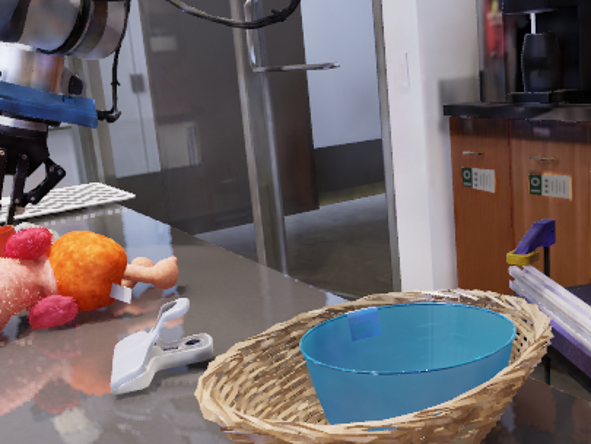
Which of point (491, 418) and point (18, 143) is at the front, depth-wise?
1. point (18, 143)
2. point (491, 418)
2
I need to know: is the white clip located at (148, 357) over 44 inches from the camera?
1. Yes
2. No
2
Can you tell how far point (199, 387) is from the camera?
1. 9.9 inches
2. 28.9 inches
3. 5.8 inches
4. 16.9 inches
4
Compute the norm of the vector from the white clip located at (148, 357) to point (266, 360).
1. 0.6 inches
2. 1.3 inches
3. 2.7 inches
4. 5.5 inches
4
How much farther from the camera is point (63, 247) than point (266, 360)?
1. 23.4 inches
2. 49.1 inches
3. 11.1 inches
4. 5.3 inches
3
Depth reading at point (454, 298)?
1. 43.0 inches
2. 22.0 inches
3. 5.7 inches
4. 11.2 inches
2
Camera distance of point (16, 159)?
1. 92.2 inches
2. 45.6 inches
2
